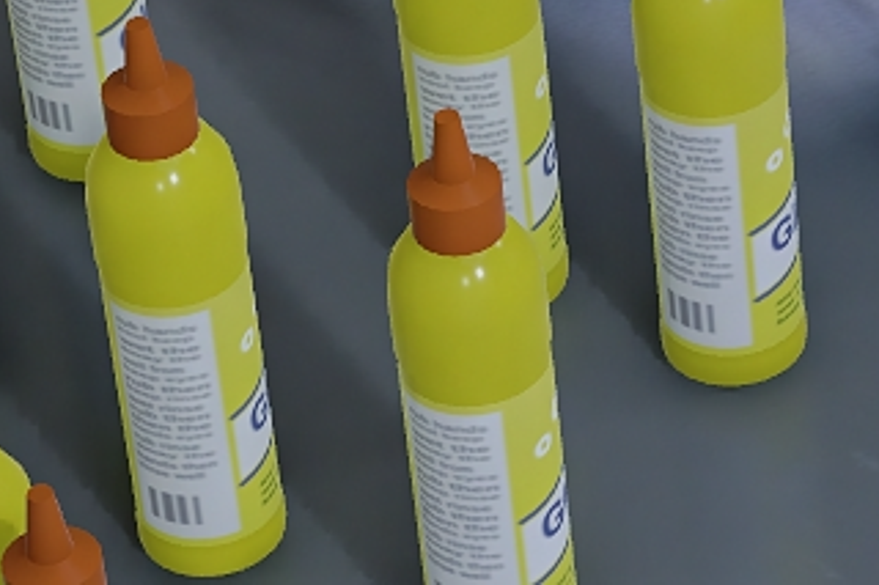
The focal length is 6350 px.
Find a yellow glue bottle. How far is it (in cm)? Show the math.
Position in the image: (457, 317)
Endpoints: (395, 358), (548, 341)
Span in the image = sqrt((548 - 395)^2 + (358 - 341)^2) = 154 px
Actual span: about 2.6 cm
Distance from the camera = focal length * actual span / span in the image = 6350 * 2.6 / 154 = 107.2 cm
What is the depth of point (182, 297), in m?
1.12
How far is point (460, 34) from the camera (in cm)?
116.8
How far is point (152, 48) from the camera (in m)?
1.10
